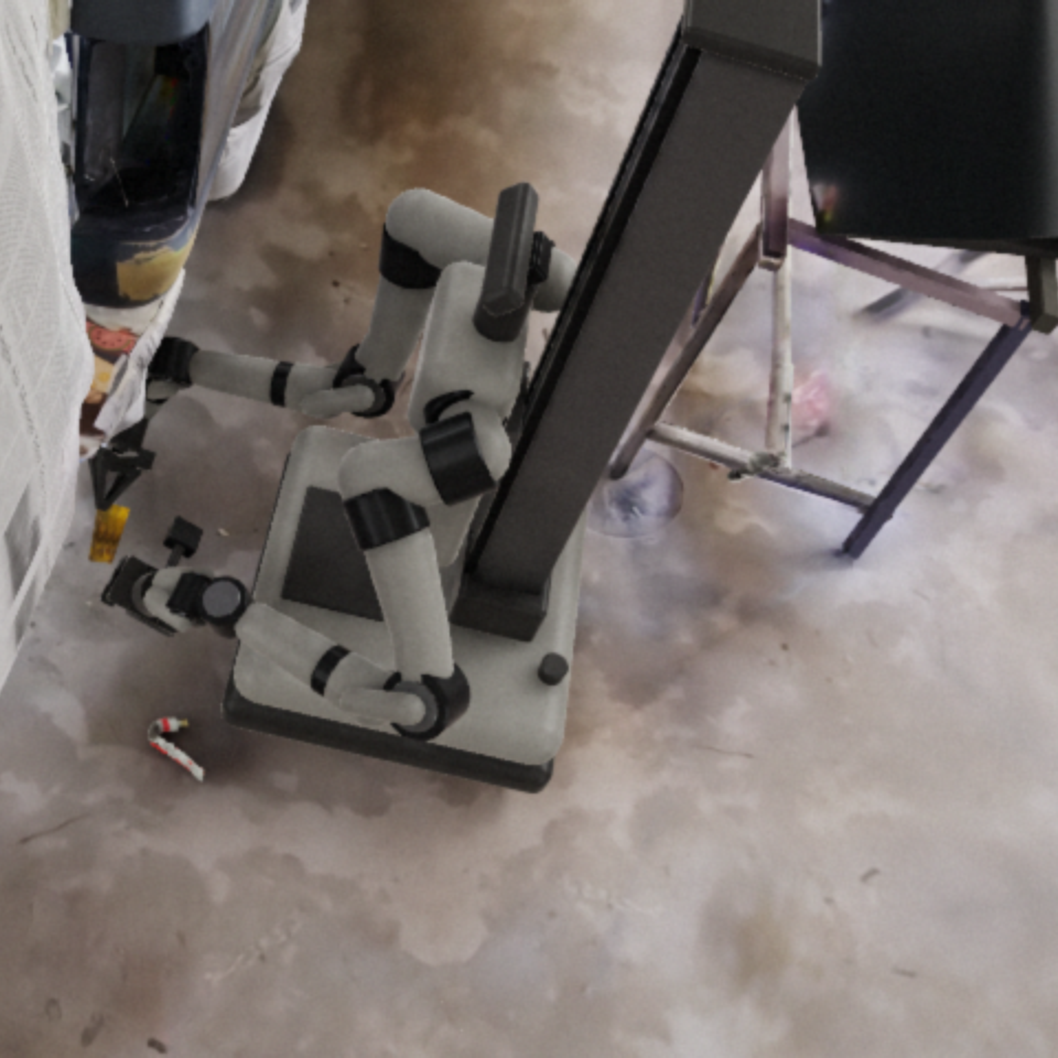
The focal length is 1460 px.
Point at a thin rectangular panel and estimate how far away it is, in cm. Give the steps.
Location: (104, 527)
Opposite edges: (97, 561), (114, 505)
Apparent size = sqrt((114 - 97)^2 + (561 - 505)^2) = 59 px
True size: about 8.6 cm
Distance = focal length * true size / apparent size = 1460 * 8.6 / 59 = 212.8 cm
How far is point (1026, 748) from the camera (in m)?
2.456
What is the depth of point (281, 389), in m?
2.023
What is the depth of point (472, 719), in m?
2.036
